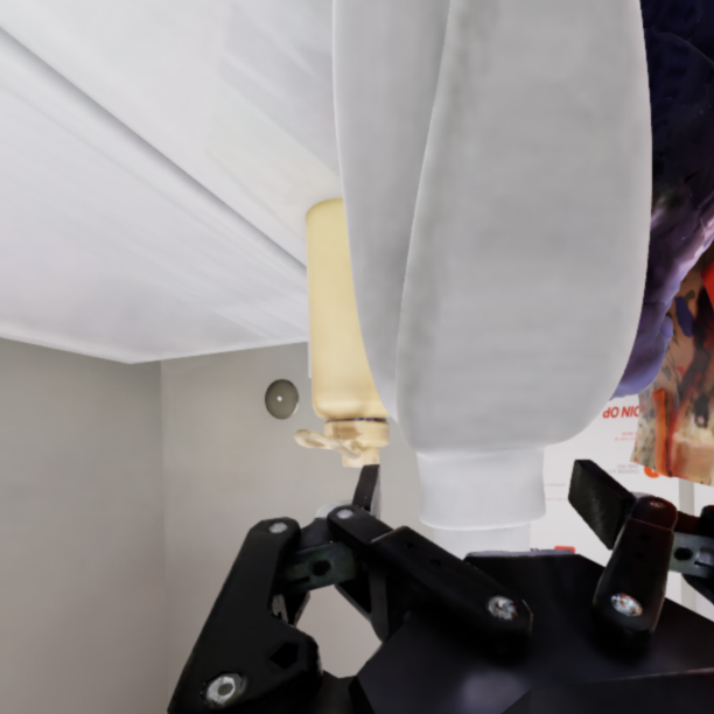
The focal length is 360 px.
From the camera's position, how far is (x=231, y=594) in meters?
0.07

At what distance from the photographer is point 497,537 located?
0.12 m

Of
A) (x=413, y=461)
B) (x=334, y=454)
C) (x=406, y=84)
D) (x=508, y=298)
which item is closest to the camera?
(x=508, y=298)

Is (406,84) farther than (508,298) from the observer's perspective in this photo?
Yes

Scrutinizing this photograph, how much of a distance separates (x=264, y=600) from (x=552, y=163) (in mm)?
106

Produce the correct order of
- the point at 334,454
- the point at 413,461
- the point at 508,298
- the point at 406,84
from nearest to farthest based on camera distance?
1. the point at 508,298
2. the point at 406,84
3. the point at 413,461
4. the point at 334,454

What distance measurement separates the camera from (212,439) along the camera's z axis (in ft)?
3.60

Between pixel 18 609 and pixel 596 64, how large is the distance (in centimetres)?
123.3

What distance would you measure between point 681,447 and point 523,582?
1.168ft

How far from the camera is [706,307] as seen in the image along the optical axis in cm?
22.1

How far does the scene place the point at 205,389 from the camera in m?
1.15

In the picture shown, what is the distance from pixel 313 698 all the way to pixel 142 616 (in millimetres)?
1304

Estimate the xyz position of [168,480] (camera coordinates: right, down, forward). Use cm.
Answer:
(-53.8, 40.7, 114.2)

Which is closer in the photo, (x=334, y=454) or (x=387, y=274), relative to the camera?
(x=387, y=274)

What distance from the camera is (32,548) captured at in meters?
0.87

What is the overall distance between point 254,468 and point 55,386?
469 millimetres

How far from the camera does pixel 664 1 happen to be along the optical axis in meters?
0.15

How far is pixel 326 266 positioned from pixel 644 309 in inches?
10.87

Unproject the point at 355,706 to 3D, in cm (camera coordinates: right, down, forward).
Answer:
(-0.1, 6.2, 5.0)

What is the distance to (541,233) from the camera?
0.08 meters

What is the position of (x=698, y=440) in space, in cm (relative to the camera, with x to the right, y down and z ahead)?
(30.4, 7.4, 25.4)

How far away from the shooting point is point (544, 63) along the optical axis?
75mm
